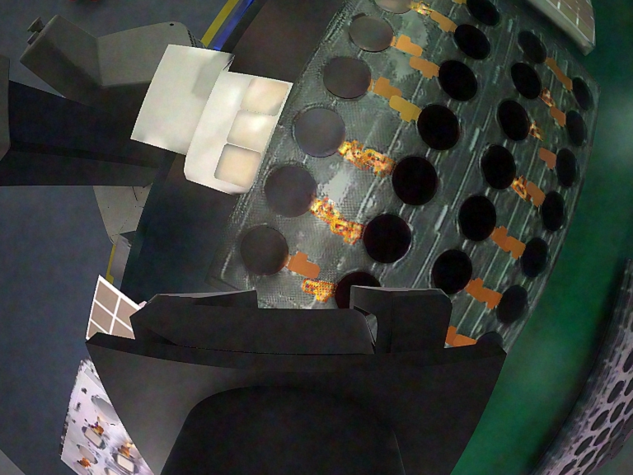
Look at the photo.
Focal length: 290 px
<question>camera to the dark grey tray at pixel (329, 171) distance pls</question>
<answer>I'd say 22.9 centimetres.</answer>
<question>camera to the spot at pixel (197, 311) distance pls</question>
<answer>I'd say 7.7 centimetres.</answer>
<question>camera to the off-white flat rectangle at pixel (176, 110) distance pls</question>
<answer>I'd say 20.5 centimetres.</answer>
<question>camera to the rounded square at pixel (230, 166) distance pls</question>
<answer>I'd say 20.0 centimetres.</answer>
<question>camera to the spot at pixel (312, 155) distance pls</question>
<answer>I'd say 22.7 centimetres.</answer>
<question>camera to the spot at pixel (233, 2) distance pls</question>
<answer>I'd say 85.5 centimetres.</answer>
